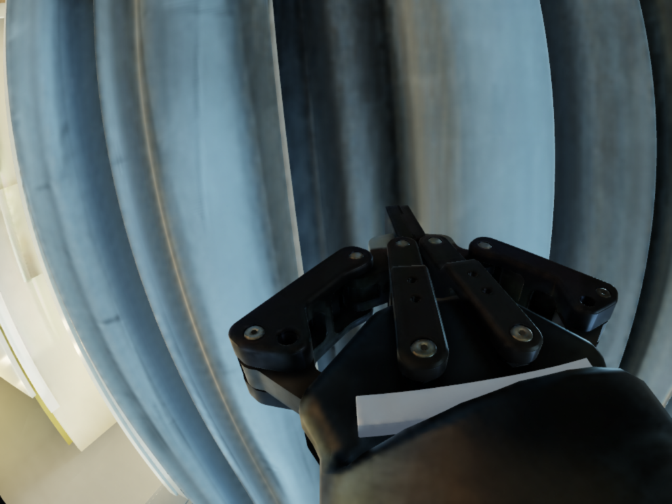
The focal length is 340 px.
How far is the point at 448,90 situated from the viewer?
163 millimetres

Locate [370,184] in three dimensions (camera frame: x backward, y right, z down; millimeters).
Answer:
(-270, 28, -54)

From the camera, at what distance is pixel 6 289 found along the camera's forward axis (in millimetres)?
1062

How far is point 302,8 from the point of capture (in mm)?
259

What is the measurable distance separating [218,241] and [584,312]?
258 millimetres

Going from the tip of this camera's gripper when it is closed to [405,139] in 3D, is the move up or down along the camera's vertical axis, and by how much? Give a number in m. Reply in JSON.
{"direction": "up", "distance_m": 0.070}

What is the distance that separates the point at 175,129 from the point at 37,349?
178.5 cm

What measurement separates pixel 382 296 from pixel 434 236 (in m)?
0.031

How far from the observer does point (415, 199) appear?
0.757 ft

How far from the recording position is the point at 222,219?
0.268m

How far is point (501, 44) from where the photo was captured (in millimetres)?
148

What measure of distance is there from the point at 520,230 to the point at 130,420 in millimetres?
683

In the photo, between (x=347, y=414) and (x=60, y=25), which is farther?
(x=60, y=25)

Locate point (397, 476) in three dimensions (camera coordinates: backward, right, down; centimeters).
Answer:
(-3.8, 0.8, 3.0)

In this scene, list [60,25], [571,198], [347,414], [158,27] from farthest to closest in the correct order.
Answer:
1. [60,25]
2. [571,198]
3. [158,27]
4. [347,414]

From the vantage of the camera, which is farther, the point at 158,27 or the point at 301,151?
the point at 301,151

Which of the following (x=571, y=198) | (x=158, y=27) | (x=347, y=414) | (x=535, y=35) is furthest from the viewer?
(x=571, y=198)

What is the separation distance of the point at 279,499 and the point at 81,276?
0.444m

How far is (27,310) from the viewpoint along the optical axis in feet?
3.810

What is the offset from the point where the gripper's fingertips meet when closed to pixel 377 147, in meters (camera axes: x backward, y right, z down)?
(-0.096, 0.003, -0.071)

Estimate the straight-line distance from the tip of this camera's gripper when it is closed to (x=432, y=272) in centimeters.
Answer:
5.9

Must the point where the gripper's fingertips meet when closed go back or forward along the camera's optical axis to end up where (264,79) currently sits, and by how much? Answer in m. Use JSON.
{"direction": "forward", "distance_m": 0.055}

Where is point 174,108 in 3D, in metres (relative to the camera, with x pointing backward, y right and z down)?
(-0.224, -0.123, -0.110)

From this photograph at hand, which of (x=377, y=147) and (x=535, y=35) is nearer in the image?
(x=535, y=35)

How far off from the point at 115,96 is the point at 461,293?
1.073 ft

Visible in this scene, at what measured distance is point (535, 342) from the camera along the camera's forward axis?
69 millimetres

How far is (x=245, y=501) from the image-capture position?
2.264 ft
